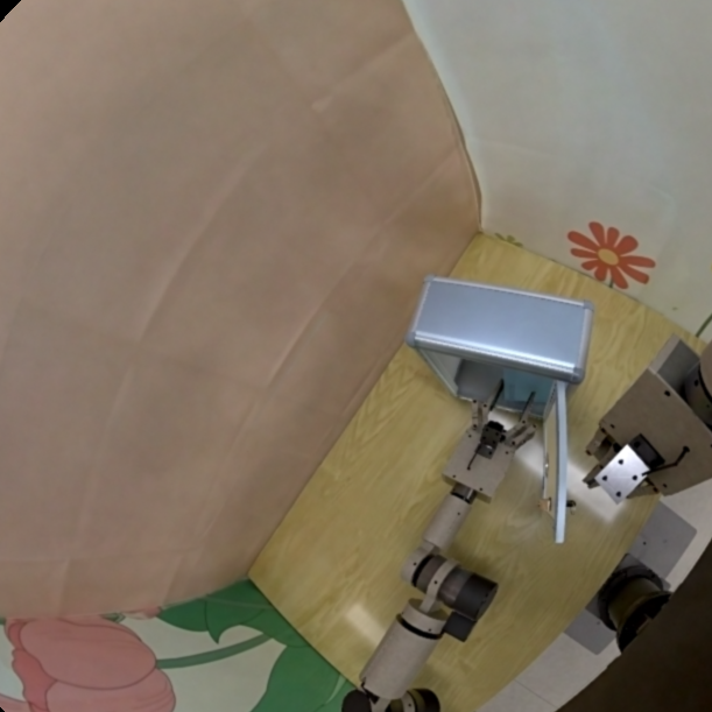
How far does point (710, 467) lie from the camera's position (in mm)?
119

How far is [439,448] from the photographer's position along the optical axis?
24.81 inches

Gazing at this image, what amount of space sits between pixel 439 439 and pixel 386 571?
11.16 inches

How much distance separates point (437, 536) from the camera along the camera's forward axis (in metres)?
0.41

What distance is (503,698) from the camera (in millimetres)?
848

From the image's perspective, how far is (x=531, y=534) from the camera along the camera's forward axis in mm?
502

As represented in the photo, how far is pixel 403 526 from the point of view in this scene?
61.1 cm

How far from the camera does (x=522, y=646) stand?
0.43 metres

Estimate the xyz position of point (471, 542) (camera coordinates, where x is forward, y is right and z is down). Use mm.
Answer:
(545, 203, 335)

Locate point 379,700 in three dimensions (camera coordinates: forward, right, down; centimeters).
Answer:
(30.5, 2.1, 45.5)

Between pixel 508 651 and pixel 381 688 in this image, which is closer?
pixel 381 688

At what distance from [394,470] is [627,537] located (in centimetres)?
46.5

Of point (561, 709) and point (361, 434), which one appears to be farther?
point (361, 434)

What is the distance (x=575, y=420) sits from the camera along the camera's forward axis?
0.53m

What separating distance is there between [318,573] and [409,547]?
21.9cm

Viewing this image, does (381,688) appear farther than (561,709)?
Yes

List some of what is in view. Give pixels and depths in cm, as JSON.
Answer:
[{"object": "rectangular box", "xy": [463, 325], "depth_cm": 38.6}]

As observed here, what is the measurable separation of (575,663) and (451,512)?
1263mm
